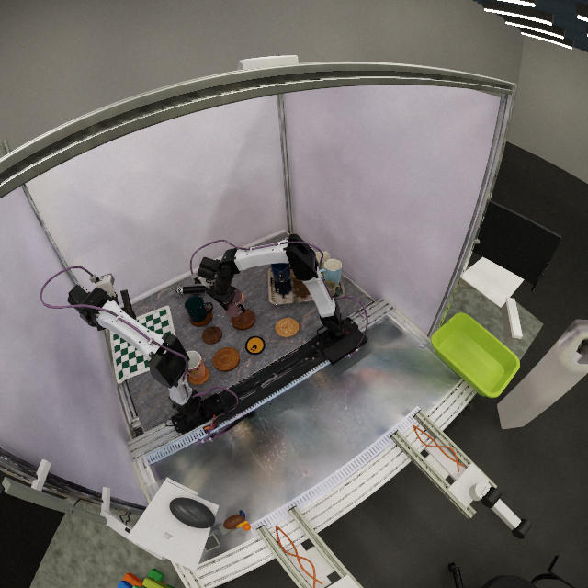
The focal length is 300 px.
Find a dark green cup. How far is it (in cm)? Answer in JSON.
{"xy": [197, 313], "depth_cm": 125.6}
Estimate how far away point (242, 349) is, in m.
1.205
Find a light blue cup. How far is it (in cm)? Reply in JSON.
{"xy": [333, 275], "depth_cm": 135.0}
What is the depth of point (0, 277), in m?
0.530
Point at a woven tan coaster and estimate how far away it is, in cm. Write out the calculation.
Position in the image: (287, 330)
Edge pixels: (276, 332), (297, 322)
Span in the image = sqrt((297 - 276)^2 + (332 - 322)^2) = 23 px
Actual span ≈ 10.0 cm
Distance = focal length * actual span / span in the image = 300 * 10.0 / 23 = 130.4 cm
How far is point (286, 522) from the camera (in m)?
0.738
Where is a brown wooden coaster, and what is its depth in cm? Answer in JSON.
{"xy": [221, 360], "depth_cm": 116.3}
